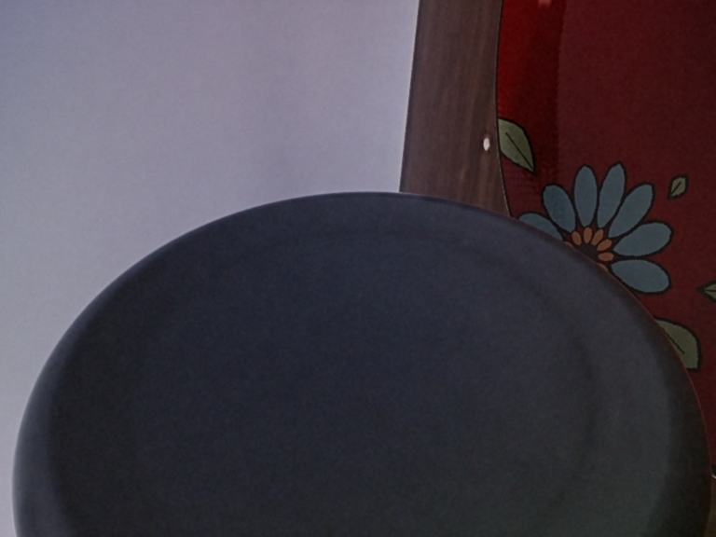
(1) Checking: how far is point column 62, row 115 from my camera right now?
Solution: 11.9 in
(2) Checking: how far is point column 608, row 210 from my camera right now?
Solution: 5.2 in
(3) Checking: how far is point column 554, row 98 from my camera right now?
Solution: 5.8 in
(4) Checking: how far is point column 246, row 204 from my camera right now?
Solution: 13.8 in
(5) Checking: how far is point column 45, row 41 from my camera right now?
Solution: 11.2 in
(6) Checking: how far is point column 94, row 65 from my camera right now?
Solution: 11.6 in
